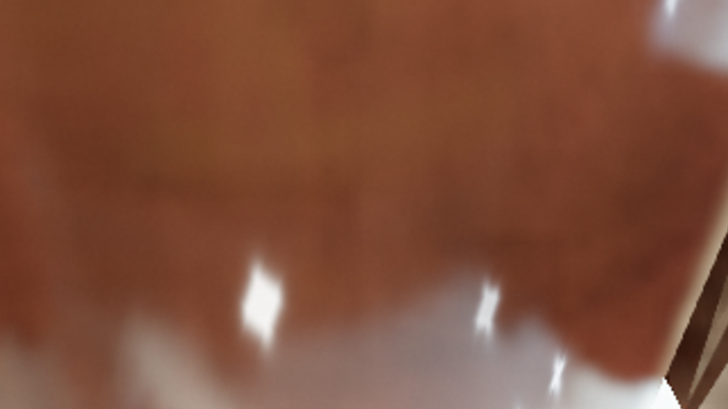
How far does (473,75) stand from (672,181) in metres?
0.011

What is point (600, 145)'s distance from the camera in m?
0.025

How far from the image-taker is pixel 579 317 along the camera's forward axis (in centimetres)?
3.1

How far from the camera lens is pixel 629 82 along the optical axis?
24mm

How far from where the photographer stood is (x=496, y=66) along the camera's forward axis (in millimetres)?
22

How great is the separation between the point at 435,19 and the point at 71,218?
0.047 feet

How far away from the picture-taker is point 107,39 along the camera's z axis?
19 mm

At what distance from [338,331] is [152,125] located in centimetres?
1.1

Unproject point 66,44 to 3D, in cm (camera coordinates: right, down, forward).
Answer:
(-0.9, -0.5, 1.9)

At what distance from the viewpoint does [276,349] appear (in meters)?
0.028

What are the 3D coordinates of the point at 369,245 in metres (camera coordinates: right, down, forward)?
(0.000, 0.001, 0.025)

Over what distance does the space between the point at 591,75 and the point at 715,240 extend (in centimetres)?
1.6

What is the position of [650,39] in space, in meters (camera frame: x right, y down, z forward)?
(0.009, -0.005, 0.023)

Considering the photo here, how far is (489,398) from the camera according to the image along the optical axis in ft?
0.107

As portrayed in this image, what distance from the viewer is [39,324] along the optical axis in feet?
0.088

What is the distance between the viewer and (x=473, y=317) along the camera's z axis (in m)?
0.029
